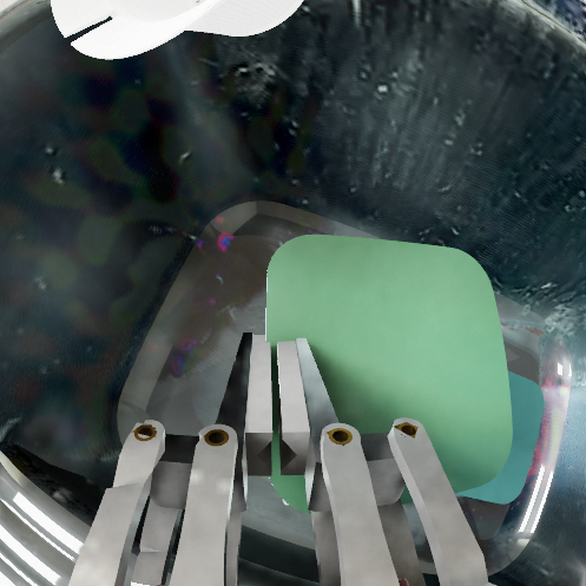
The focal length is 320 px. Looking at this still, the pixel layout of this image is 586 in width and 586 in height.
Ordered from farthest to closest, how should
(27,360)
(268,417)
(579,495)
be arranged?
(579,495) → (27,360) → (268,417)

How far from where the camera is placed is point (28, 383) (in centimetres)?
13.7

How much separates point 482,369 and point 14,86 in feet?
0.883

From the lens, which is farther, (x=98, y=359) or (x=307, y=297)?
(x=98, y=359)

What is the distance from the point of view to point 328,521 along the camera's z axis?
0.238 feet

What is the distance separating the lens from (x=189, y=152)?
0.729 feet

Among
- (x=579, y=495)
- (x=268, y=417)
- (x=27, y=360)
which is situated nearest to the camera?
(x=268, y=417)

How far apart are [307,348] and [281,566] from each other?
158mm

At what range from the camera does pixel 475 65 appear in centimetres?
12.6

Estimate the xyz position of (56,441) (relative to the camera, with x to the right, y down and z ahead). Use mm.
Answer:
(-150, 93, 148)

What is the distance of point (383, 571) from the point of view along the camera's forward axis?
38mm

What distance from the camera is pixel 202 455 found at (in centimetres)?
6.3

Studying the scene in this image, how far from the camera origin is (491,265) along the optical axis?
25.2cm

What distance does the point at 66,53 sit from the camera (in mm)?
103

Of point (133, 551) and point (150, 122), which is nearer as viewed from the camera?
point (133, 551)

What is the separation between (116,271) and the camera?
0.192 meters

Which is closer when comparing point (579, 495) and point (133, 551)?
point (133, 551)

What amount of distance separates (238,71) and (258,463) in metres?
0.227

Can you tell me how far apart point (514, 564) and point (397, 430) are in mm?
301

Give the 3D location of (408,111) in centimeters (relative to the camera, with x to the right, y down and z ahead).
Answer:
(7.4, -11.5, 17.2)

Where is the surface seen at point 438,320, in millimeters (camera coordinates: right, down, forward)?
(72, 12, 148)

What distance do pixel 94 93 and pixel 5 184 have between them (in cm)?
7.2

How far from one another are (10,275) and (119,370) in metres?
0.122
